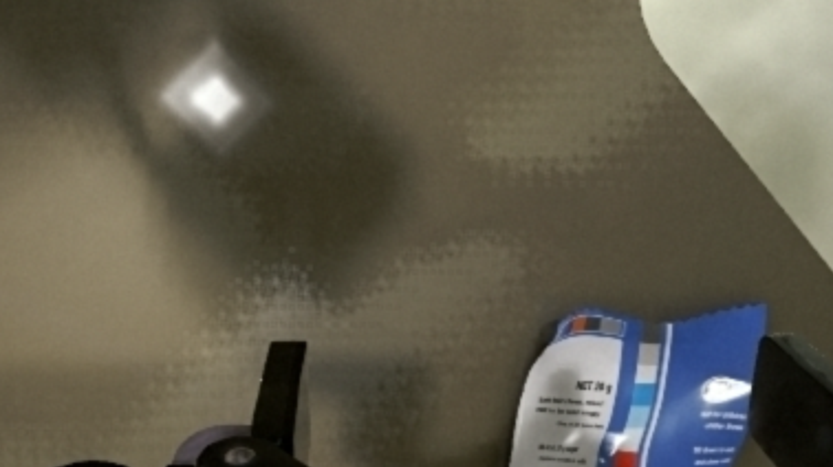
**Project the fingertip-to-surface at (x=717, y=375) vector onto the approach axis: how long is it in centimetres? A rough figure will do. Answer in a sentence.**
It's 6 cm.

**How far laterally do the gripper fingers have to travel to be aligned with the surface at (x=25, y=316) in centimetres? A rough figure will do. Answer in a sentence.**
My estimate is 13 cm left.

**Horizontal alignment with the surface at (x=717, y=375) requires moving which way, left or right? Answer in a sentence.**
The answer is right.

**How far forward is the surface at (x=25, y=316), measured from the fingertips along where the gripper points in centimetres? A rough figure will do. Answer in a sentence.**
That'd be 6 cm.

